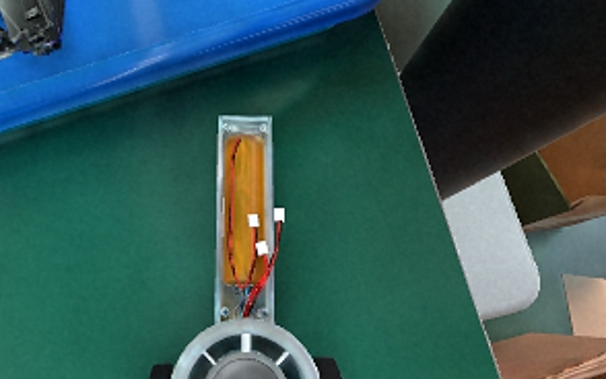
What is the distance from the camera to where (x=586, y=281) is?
109.1cm

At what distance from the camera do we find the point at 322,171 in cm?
24.6

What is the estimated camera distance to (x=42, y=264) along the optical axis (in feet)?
0.660

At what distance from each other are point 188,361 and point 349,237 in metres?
0.117

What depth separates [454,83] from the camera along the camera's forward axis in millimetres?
316

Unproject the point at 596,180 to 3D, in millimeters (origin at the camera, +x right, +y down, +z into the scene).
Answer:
(611, -8, 1037)

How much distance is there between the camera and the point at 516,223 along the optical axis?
805mm

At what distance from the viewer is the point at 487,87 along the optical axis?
29.6 centimetres

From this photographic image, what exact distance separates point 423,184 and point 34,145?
0.732 feet

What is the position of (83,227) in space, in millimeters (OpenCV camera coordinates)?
(-123, 22, 211)

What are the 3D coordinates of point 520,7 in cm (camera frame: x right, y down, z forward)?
(10.7, -9.2, 25.2)

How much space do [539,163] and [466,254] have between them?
0.202 metres

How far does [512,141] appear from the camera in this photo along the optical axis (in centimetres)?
33.0

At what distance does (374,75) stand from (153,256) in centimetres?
16.9

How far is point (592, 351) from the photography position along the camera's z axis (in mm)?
771

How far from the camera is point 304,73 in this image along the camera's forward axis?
0.262 metres

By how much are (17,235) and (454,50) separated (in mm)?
294
